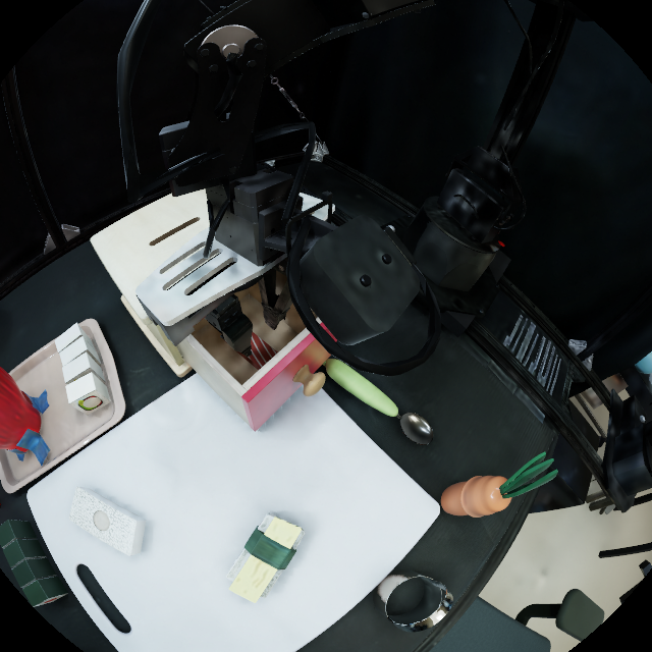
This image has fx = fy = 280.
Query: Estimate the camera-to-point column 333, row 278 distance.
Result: 10.7 cm
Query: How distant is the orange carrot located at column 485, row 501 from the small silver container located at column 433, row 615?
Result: 10.4 cm
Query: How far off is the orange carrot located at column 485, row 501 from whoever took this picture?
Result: 17.4 cm
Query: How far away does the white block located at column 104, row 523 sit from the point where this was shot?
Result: 14.2 cm
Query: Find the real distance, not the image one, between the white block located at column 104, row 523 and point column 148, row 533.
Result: 4.1 cm
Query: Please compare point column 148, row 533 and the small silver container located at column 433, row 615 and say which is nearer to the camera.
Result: the small silver container located at column 433, row 615
